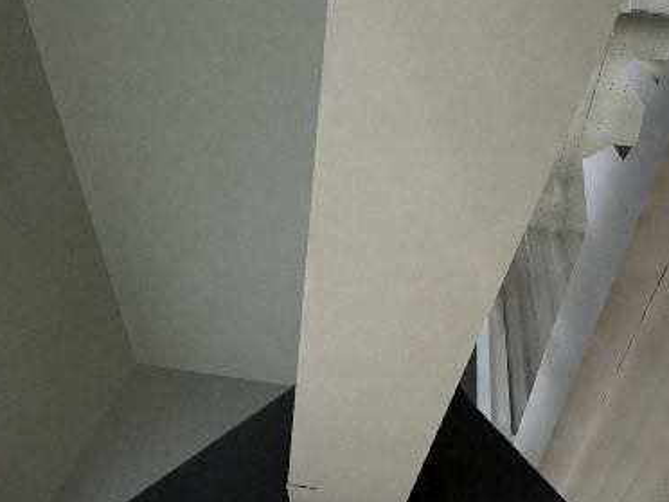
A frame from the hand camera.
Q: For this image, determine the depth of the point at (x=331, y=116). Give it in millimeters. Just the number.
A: 24
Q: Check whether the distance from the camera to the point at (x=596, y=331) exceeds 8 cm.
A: Yes.
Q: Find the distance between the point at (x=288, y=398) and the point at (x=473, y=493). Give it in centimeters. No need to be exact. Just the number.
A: 3
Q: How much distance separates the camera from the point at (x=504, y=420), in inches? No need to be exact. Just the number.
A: 11
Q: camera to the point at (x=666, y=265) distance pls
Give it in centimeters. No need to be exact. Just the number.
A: 12
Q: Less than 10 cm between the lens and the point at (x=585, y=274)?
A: No.
